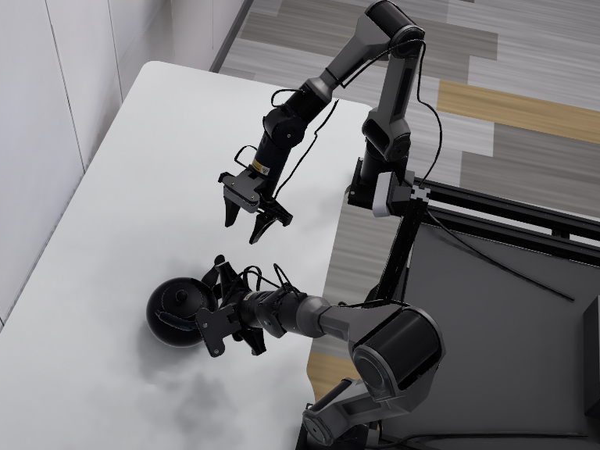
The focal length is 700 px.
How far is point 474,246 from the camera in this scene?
1514mm

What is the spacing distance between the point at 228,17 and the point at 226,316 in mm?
2060

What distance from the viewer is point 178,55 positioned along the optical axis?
234.7cm

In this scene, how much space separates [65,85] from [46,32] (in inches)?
5.70

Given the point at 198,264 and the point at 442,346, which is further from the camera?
the point at 198,264

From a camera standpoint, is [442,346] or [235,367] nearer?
[442,346]

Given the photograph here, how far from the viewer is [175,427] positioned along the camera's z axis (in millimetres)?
1219

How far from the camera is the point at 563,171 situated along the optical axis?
8.996 ft

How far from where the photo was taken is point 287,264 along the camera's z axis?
4.752 ft

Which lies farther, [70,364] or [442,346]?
[70,364]

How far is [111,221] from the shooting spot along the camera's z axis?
147.2 cm

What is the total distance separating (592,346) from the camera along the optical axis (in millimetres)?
1341

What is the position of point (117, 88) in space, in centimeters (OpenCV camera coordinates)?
(-48.7, -36.4, 186.6)

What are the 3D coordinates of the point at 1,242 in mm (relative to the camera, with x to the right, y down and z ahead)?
(-532, 31, 1241)

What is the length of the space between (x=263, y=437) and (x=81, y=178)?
2.360 feet

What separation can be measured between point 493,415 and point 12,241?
0.936 m

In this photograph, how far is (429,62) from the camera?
3066mm
